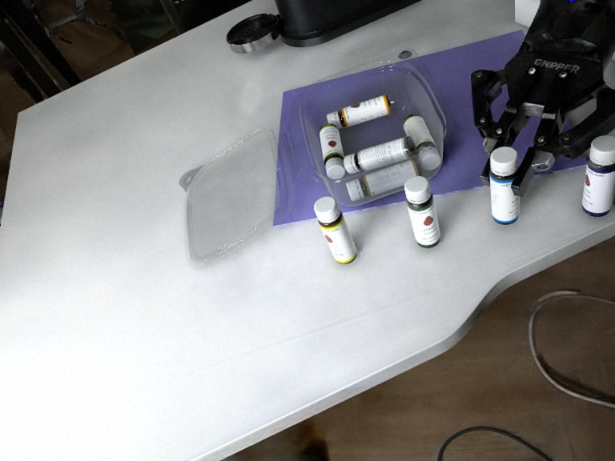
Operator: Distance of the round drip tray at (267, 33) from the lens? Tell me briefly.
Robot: The camera is 80.9 centimeters from the round drip tray at (267, 33).
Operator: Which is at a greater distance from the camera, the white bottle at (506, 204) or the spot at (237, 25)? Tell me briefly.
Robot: The spot at (237, 25) is more distant.
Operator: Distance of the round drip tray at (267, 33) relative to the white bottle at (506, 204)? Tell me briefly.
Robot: 51.8 centimeters or so.
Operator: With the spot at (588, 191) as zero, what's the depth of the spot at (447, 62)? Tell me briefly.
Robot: About 22.4 centimeters further away.
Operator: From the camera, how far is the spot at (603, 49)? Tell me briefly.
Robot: The depth is 41.9 centimeters.
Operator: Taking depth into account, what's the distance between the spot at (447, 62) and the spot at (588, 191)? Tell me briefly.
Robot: I get 29.6 centimeters.
